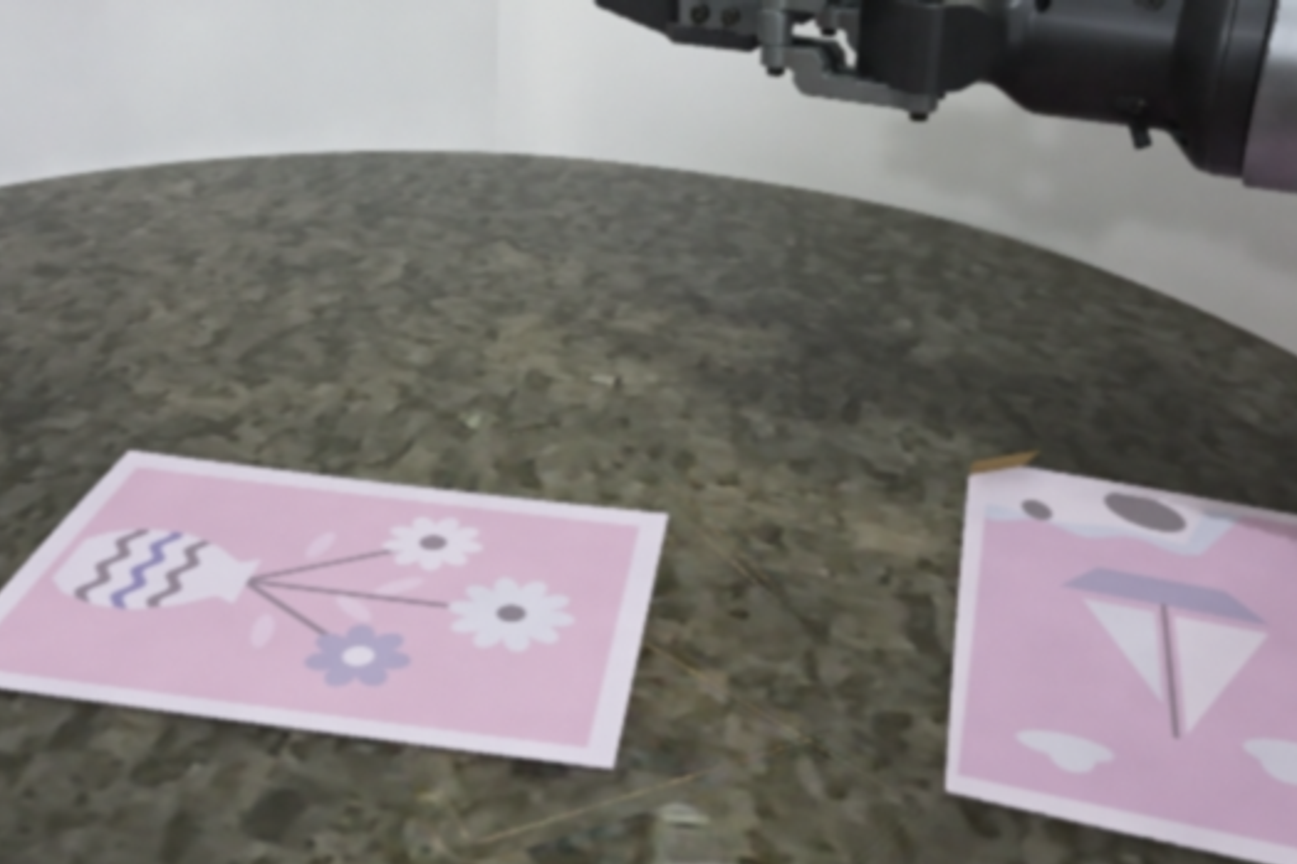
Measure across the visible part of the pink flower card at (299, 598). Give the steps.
Real size ~ 18.8 cm
Opposite edges: (23, 564), (641, 641)
Apparent size = sqrt((641 - 23)**2 + (641 - 564)**2) = 623 px
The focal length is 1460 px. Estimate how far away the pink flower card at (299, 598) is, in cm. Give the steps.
Distance from the camera = focal length * real size / apparent size = 1460 * 18.8 / 623 = 44.1 cm
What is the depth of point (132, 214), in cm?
71.1
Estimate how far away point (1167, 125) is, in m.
0.406
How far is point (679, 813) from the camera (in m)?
0.368
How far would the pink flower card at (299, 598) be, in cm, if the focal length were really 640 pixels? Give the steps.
Distance from the camera = focal length * real size / apparent size = 640 * 18.8 / 623 = 19.3 cm
